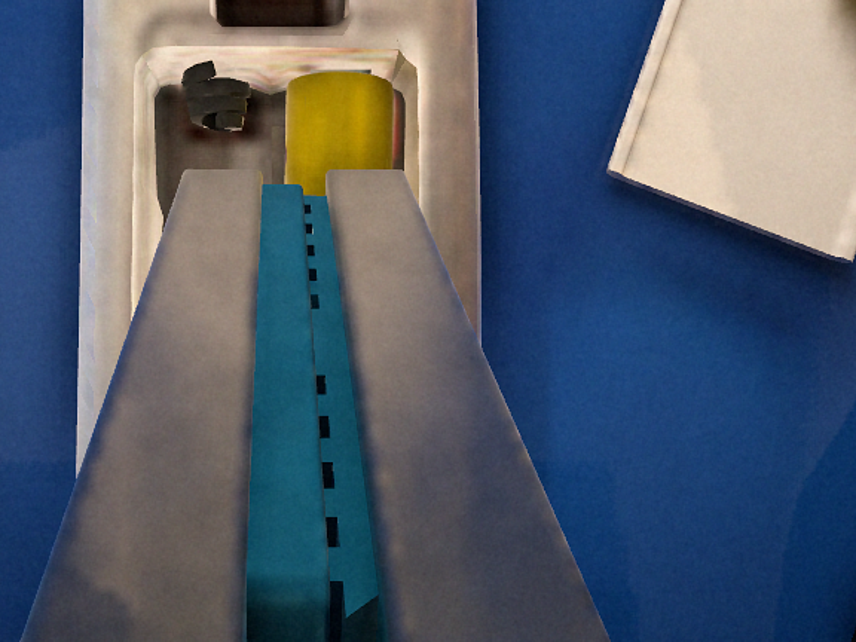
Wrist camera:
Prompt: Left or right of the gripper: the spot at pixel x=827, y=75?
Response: right

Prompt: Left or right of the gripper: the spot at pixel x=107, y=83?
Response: left

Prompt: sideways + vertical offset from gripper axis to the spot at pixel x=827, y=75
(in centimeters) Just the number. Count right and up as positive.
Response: 5.6, 1.1

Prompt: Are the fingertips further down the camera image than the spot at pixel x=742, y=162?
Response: yes

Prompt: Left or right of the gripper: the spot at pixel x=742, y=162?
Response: right

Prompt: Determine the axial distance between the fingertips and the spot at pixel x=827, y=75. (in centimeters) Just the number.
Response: 3.5

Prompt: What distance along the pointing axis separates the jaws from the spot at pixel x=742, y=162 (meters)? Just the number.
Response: 0.031

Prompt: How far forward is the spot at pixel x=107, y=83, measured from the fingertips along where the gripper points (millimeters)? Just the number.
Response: 21

